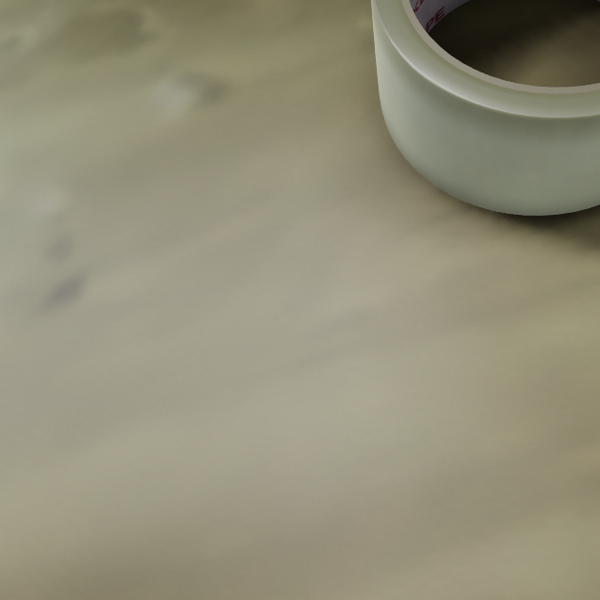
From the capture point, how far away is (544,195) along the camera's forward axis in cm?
20.5

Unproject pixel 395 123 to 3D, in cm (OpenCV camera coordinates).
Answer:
(2.8, -5.2, 22.0)

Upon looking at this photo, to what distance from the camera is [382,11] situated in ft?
0.63

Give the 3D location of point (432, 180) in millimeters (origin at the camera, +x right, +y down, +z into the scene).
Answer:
(39, -36, 223)

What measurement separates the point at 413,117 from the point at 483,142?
2.3 cm

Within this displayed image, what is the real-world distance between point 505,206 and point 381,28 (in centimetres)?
6.1

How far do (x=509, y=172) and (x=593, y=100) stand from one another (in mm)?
30

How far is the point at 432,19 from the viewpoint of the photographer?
243 mm

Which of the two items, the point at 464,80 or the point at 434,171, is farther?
the point at 434,171

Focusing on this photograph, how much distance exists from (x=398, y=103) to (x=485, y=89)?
1.28 inches

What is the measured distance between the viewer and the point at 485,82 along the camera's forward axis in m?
0.18

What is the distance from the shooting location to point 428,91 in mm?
187

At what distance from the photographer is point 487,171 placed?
0.661 feet

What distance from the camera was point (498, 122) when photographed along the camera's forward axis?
18.0 cm

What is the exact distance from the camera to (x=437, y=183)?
0.22 metres

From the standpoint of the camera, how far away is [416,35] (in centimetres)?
18.9

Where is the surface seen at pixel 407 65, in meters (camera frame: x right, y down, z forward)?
(0.027, -0.058, 0.187)

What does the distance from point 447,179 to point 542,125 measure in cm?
4.2
